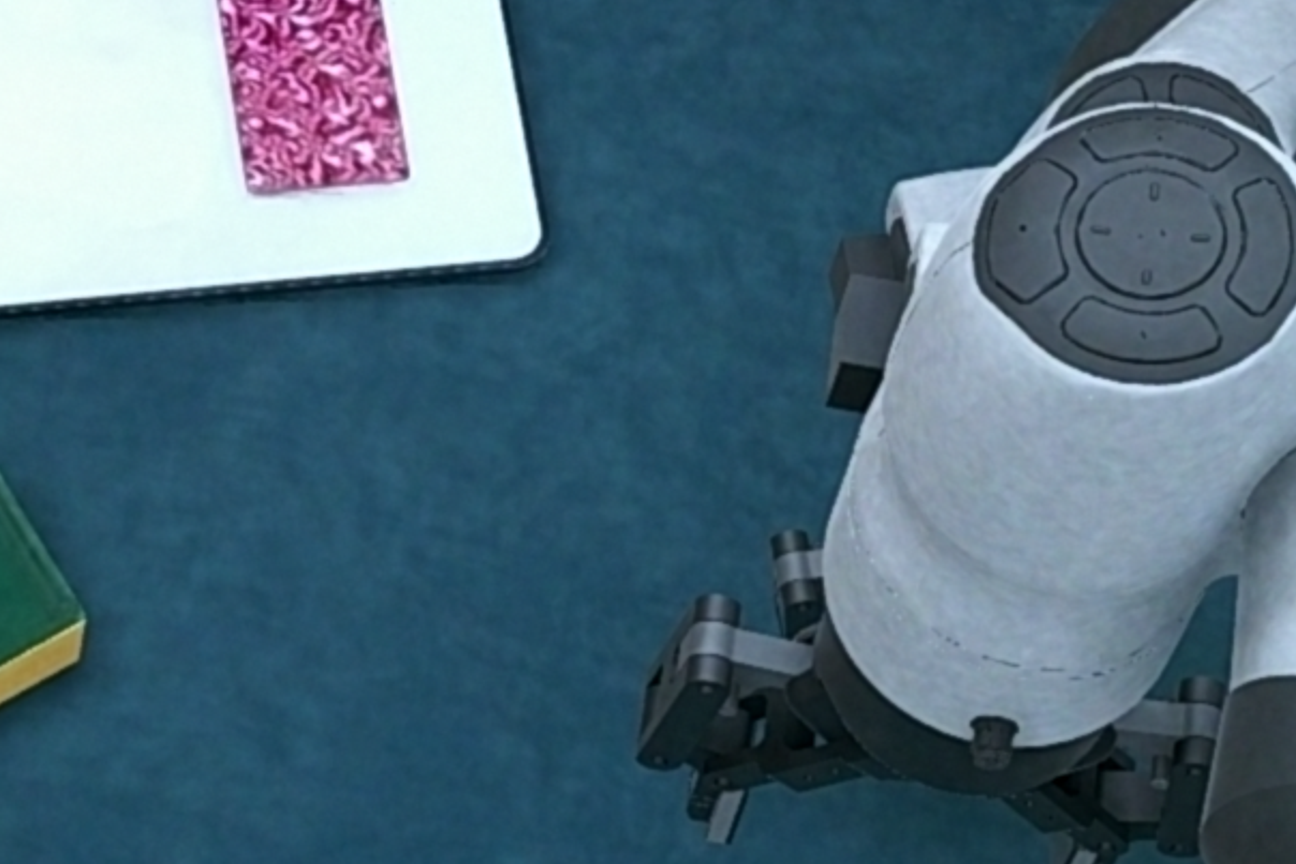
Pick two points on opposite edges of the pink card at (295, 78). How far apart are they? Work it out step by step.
Real size ≈ 5.7 cm
Edges: (229, 89), (392, 64)
Size in the image = √((392 − 229)² + (89 − 64)²) = 165 px
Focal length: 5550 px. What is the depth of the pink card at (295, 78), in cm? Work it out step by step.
Depth = focal length × real size ÷ size in the image = 5550 × 5.7 ÷ 165 = 191.7 cm
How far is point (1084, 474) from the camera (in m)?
1.199
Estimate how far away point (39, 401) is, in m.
1.846
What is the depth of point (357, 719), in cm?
180.4
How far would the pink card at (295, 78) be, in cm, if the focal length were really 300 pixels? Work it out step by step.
Depth = focal length × real size ÷ size in the image = 300 × 5.7 ÷ 165 = 10.4 cm
